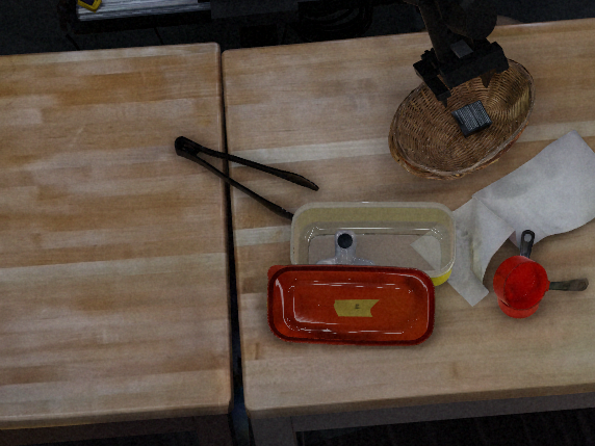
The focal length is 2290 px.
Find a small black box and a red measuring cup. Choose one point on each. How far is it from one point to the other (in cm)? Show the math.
Small black box: at (473, 112), depth ≈ 340.2 cm
Red measuring cup: at (514, 283), depth ≈ 326.8 cm
Gap across the image ≈ 24.8 cm
Depth gap = 340.2 − 326.8 = 13.4 cm
Total distance = √(gap across the image² + depth gap²) = √(24.8² + 13.4²) = 28.2 cm
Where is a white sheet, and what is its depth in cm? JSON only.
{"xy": [569, 176], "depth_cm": 340.0}
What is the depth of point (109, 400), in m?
3.236
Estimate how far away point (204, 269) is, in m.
3.335
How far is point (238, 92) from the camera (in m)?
3.481
